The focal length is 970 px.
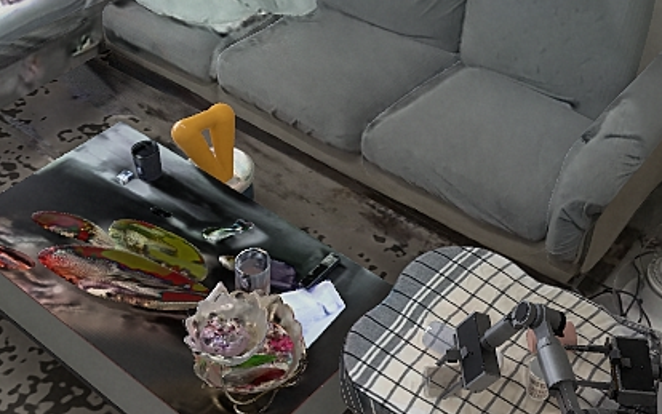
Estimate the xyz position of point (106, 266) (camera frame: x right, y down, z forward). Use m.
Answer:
(-0.609, 0.161, 2.606)

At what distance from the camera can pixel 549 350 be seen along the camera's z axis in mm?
1970

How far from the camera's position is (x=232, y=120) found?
3.073m

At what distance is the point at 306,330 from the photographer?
2521 millimetres

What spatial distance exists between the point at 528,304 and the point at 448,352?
0.775 feet

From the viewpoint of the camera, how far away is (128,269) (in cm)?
259.3

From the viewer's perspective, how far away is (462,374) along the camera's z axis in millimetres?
2160

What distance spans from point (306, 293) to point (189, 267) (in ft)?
1.078

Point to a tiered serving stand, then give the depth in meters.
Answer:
(242, 333), 2.188 meters

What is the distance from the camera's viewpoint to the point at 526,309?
6.704 ft

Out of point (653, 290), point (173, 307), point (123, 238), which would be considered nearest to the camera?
point (173, 307)

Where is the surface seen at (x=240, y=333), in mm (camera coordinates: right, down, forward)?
(-205, 286, 2185)

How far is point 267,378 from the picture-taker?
226.9cm

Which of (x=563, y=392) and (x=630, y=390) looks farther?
(x=630, y=390)

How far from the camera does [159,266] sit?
260.6 cm

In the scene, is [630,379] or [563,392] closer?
[563,392]

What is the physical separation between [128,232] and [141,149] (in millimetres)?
324

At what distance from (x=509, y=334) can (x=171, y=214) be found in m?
1.141
